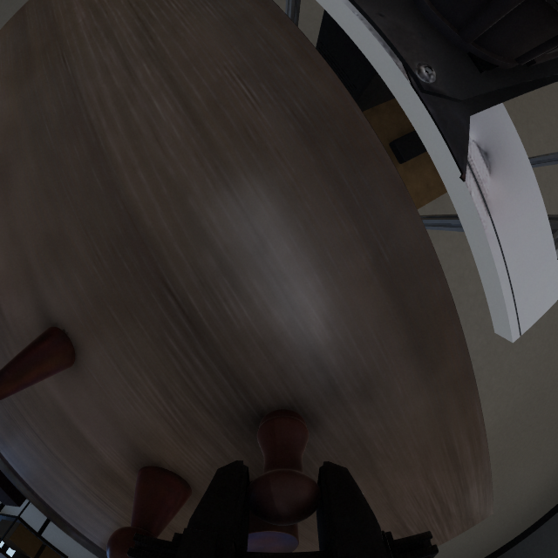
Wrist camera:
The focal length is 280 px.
TCP lateral offset to the cone ... left: 11.7cm
jaw tips to the cone forward along the approach axis ... 1.2cm
